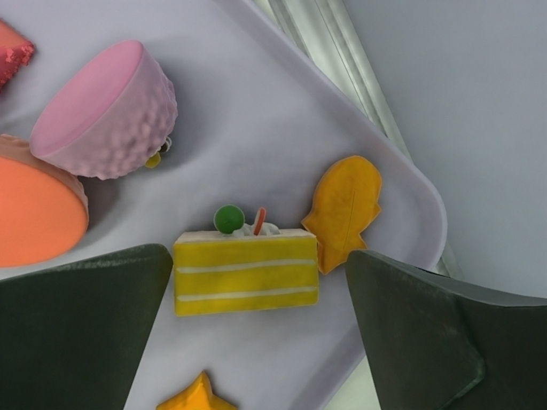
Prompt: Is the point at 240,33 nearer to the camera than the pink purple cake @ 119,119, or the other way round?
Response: The pink purple cake @ 119,119

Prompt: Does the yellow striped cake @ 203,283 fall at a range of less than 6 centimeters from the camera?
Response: Nope

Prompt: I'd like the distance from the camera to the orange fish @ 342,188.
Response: 14.2 centimeters

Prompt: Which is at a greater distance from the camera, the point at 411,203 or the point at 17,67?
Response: The point at 411,203

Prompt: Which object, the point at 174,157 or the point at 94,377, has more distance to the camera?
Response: The point at 174,157

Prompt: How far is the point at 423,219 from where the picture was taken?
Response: 16.4 centimeters

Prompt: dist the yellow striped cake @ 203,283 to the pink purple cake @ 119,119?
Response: 7.1 centimeters

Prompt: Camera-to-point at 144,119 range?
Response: 9.7 centimeters

